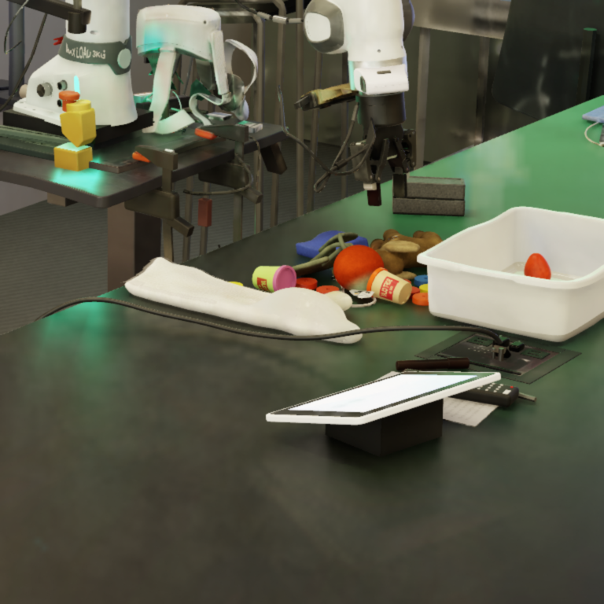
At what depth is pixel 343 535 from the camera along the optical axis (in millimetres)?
2810

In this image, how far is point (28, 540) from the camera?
2.771 meters

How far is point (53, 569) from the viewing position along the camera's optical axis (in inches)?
106.26

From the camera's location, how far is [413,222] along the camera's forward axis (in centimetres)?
406.7

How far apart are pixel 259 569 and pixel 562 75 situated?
119.66 inches

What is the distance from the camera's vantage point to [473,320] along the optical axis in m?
3.528

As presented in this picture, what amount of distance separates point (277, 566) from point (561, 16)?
9.935 feet

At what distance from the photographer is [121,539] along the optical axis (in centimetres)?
278.3

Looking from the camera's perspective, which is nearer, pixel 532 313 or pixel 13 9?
pixel 532 313

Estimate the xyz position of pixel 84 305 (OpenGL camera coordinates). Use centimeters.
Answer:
(-33.2, -0.5, -359.1)

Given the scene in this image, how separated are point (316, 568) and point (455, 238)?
1023 millimetres

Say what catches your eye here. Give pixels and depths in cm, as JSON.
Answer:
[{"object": "tablet", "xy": [402, 398], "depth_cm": 303.7}, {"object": "virtual reality headset", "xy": [154, 22], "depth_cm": 416.0}, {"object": "grey block", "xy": [402, 208], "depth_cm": 410.2}, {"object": "white cloth", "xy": [168, 279], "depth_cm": 363.3}]

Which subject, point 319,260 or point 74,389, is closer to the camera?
point 74,389

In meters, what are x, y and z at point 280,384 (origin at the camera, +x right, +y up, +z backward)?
(-0.030, -0.115, -3.292)

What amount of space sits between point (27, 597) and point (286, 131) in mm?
1094

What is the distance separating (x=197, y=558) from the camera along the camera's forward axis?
273.7 centimetres

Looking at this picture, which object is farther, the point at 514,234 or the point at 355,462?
the point at 514,234

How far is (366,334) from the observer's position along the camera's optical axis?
3502 mm
